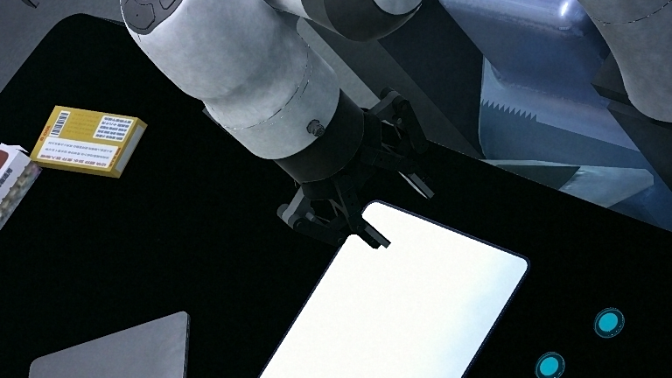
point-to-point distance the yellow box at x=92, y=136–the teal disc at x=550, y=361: 0.73 m
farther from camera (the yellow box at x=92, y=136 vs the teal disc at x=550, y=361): the yellow box
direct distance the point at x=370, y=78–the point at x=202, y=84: 0.95 m
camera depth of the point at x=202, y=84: 1.25 m
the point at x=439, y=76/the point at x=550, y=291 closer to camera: the point at x=550, y=291
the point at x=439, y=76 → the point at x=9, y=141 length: 0.55 m
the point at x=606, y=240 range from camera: 1.66 m
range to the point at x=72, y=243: 2.06 m
